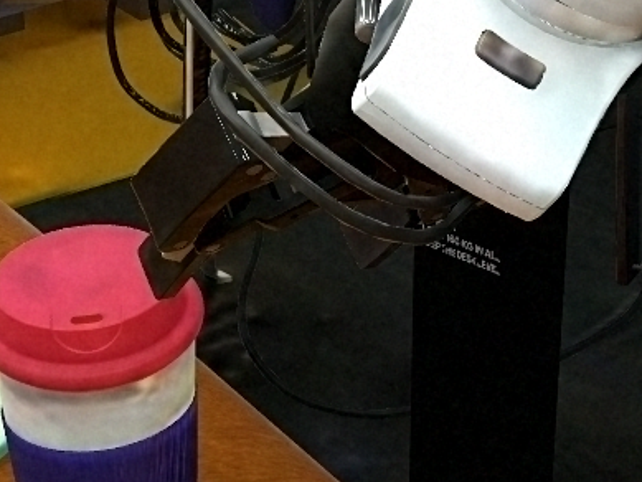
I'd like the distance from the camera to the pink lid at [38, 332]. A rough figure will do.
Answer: approximately 85 cm
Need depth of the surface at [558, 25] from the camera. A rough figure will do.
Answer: approximately 61 cm
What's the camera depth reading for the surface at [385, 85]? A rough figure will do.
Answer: approximately 59 cm
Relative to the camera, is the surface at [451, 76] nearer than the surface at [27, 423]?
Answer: yep
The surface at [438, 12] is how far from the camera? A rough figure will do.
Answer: approximately 60 cm
